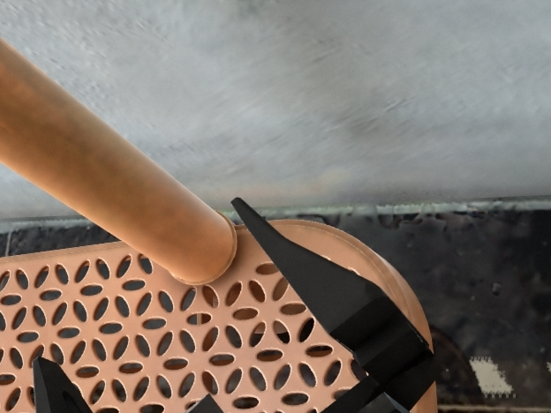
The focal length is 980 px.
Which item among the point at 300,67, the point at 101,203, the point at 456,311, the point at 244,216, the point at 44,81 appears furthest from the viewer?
the point at 456,311

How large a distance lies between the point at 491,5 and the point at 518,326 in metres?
0.247

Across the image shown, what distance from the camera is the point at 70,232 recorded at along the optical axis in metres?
0.737

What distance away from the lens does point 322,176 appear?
62.5 cm

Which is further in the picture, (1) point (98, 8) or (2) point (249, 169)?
(2) point (249, 169)

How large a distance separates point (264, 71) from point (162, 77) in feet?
0.180

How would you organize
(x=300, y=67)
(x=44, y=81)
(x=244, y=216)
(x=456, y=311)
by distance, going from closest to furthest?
(x=244, y=216), (x=44, y=81), (x=300, y=67), (x=456, y=311)

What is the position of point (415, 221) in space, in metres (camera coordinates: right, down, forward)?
(0.093, 0.010, 0.647)

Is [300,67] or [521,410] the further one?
[521,410]

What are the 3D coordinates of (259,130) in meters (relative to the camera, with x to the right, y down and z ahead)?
(-0.009, -0.044, 0.565)

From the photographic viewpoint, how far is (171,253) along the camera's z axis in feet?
1.598

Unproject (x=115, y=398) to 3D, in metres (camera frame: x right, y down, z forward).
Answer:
(-0.087, 0.105, 0.530)

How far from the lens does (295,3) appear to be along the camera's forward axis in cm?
43.3

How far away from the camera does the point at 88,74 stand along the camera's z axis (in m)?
0.514

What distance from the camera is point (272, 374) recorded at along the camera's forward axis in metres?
0.504

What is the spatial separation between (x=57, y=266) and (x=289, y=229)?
0.145 meters

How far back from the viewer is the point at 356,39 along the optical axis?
0.458m

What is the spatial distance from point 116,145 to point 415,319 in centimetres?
18.5

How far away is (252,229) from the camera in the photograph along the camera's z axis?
327mm

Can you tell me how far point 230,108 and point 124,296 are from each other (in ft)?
0.398

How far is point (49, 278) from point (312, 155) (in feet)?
0.567

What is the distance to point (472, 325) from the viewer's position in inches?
24.07

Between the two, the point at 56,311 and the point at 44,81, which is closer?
the point at 44,81
